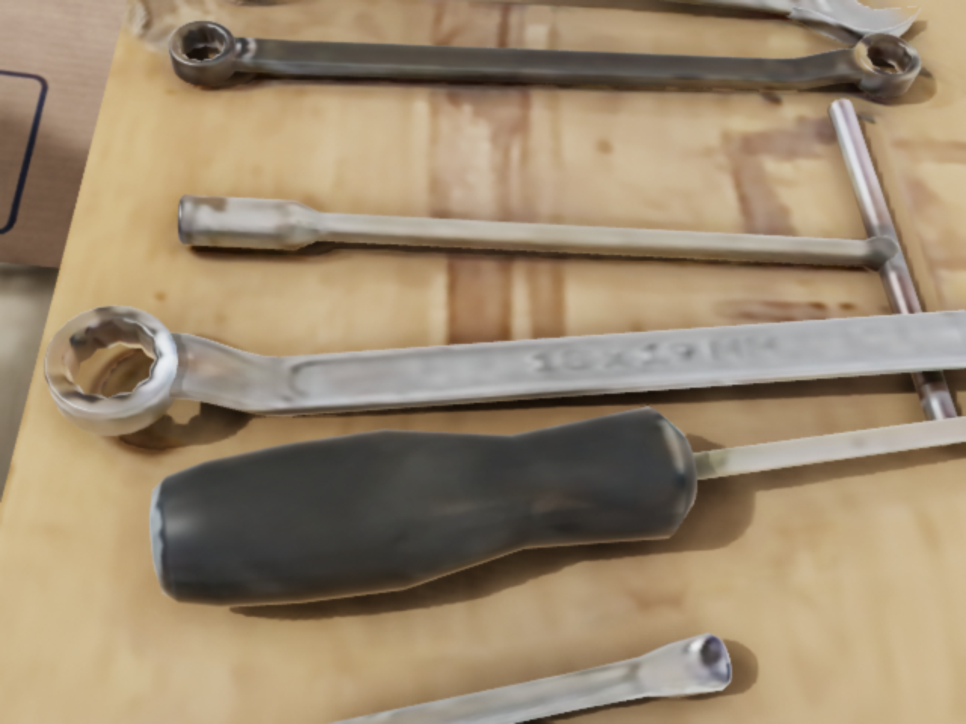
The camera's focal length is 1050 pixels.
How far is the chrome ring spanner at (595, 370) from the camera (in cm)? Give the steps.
True size: about 21.8 cm
Endpoints: (44, 370), (935, 370)
Size in the image = 935 - 44 = 891 px
Distance from the camera = focal length * true size / size in the image = 1050 * 21.8 / 891 = 25.7 cm
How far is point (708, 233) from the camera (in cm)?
29.4
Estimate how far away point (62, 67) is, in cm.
62.2
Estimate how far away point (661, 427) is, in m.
0.236
